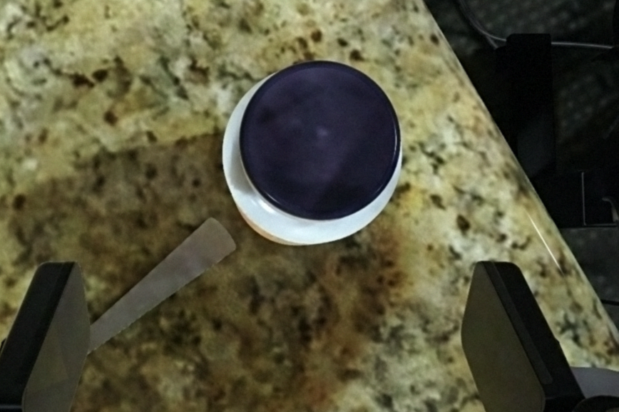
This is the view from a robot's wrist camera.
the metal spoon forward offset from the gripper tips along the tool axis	3.9 inches.
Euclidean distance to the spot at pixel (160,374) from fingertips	5.4 inches.
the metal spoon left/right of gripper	Left.
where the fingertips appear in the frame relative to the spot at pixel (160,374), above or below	Above.
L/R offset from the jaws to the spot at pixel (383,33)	Right 1.9 inches.
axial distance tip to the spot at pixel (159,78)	5.6 inches.
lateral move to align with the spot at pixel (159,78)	Left 1.7 inches.
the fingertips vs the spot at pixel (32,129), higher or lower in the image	Lower.
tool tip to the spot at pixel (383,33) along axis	6.0 inches.
